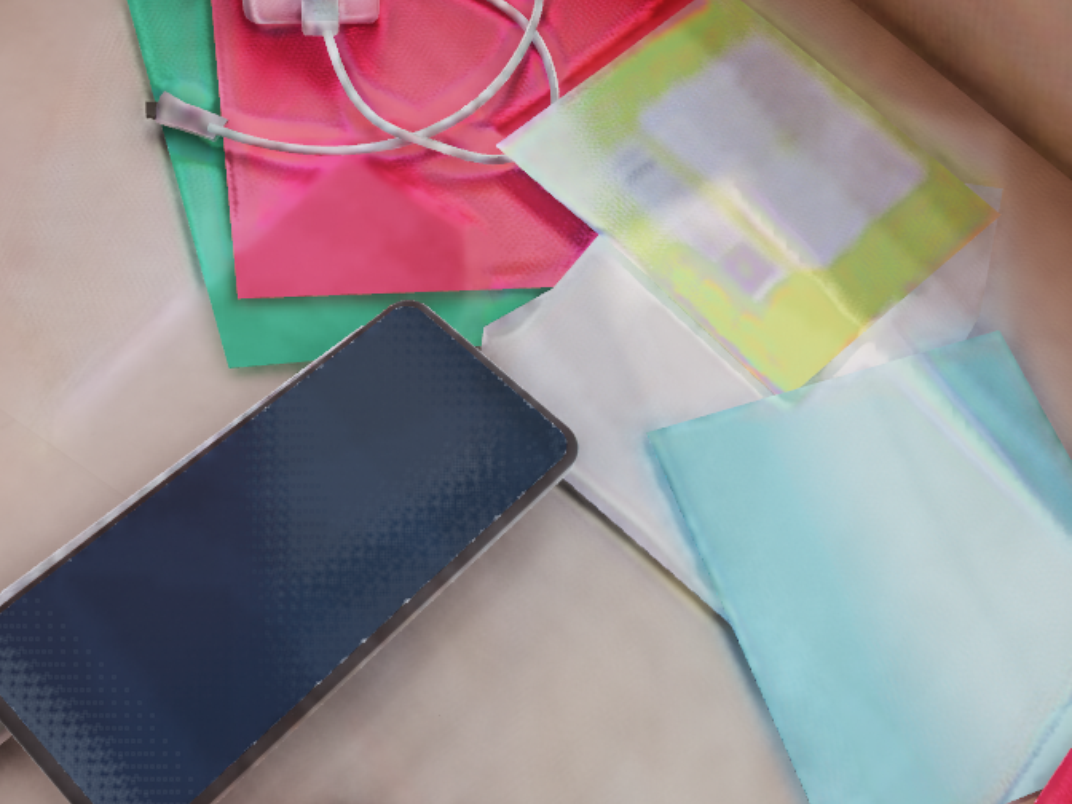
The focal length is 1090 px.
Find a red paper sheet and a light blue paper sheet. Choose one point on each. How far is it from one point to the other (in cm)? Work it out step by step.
Red paper sheet: pixel (434, 235), depth ~ 40.4 cm
Light blue paper sheet: pixel (957, 559), depth ~ 36.2 cm
Gap in the image plane ~ 21.0 cm
Depth gap = 40.4 - 36.2 = 4.2 cm
Straight-line distance = sqrt(gap in the image plane**2 + depth gap**2) = sqrt(21.0**2 + 4.2**2) = 21.4 cm
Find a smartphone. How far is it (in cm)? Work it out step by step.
Location: (388, 488)
Edges: (38, 766), (489, 360)
Size in pixels = sqrt((489 - 38)**2 + (766 - 360)**2) = 607 px
True size ~ 16.8 cm
Depth = focal length * true size / size in pixels = 1090 * 16.8 / 607 = 30.2 cm
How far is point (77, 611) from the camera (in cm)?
28.8
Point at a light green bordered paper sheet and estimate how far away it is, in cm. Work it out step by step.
Location: (753, 149)
Edges: (614, 60), (891, 308)
Size in pixels = sqrt((891 - 614)**2 + (308 - 60)**2) = 372 px
True size ~ 15.1 cm
Depth = focal length * true size / size in pixels = 1090 * 15.1 / 372 = 44.2 cm
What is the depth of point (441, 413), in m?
0.33
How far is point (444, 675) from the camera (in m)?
0.33
